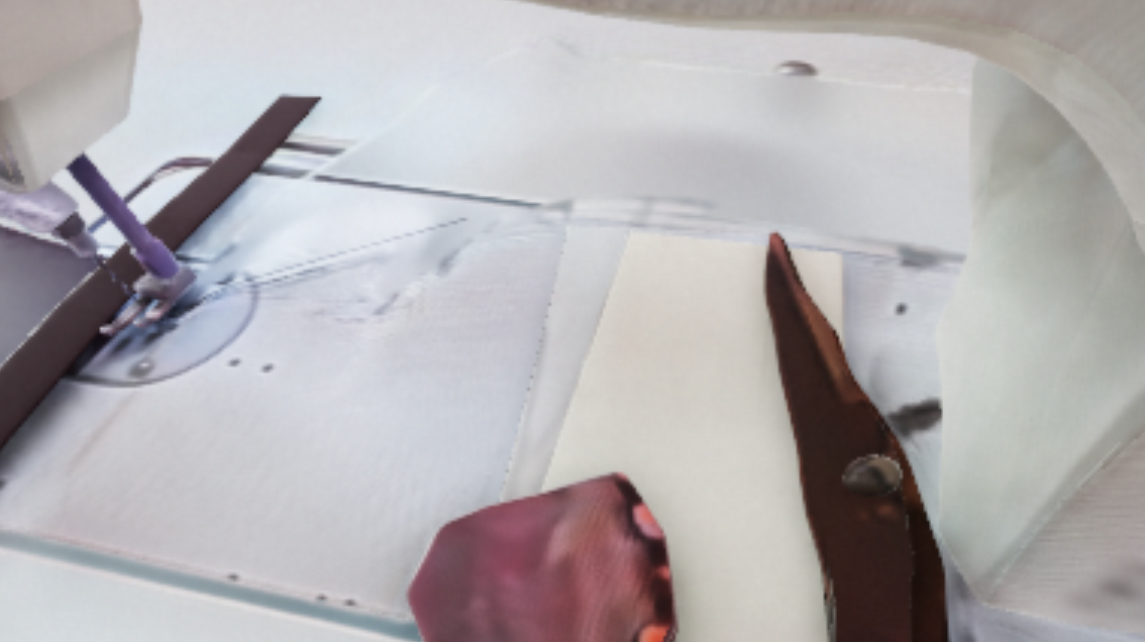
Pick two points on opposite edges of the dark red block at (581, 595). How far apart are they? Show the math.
Physical size ≈ 6.3 cm
Edge pixels: (422, 638), (672, 571)
Size in the image = √((672 − 422)² + (638 − 571)²) = 259 px
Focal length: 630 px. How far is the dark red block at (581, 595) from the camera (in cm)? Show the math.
Distance from the camera = focal length × physical size ÷ size in the image = 630 × 6.3 ÷ 259 = 15.3 cm
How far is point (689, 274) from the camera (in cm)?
24.6
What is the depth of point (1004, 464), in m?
0.140
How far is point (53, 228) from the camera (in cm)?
19.4
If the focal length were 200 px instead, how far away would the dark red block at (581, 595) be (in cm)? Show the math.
Distance from the camera = focal length × physical size ÷ size in the image = 200 × 6.3 ÷ 259 = 4.9 cm
